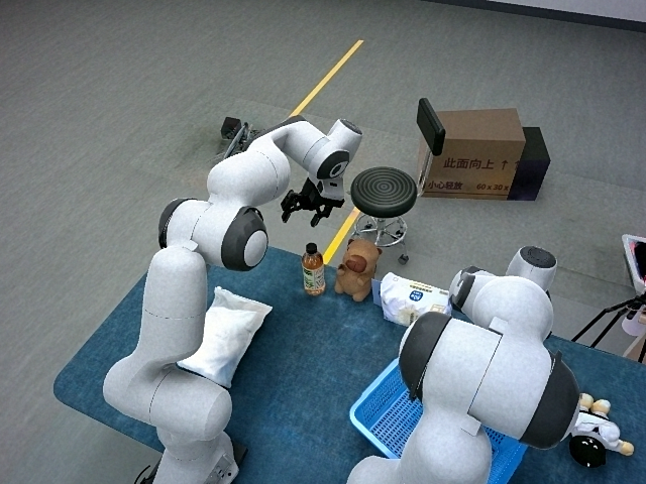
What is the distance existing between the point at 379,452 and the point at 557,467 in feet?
1.379

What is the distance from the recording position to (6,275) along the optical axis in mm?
2579

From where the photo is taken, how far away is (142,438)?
4.084 feet

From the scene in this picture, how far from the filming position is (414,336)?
614 mm

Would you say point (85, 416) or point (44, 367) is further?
point (44, 367)

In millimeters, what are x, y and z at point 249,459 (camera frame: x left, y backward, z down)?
(178, -1201, 530)

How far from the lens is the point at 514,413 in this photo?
55.8 cm

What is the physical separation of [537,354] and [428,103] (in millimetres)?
1648

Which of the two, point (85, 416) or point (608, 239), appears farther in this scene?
point (608, 239)

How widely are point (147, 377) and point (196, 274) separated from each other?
0.219 meters

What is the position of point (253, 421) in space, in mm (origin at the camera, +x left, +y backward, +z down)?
(177, -1263, 461)

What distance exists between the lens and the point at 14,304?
96.68 inches

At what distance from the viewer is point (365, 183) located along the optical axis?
229.1 centimetres

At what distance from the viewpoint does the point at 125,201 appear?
293.3 centimetres

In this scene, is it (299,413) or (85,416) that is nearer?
(299,413)

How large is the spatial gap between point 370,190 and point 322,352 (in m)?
1.053

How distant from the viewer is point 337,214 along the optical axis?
2.800 meters
